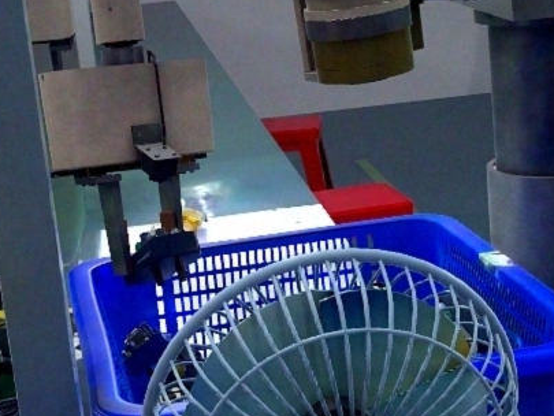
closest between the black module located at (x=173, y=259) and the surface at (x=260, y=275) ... The surface at (x=260, y=275)
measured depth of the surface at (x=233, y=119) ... 3.04m
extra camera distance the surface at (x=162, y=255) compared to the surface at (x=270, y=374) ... 0.32m
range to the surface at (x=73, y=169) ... 1.21m
